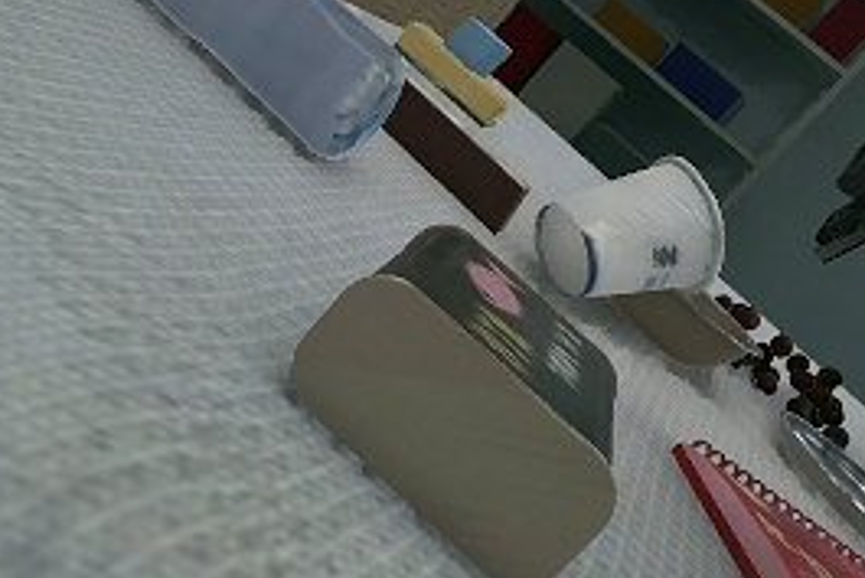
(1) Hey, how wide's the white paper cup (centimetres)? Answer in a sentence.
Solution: In reality, the white paper cup is 6.3 cm wide.
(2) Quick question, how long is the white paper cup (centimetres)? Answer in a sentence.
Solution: The longest visible dimension of the white paper cup is 10.1 cm.
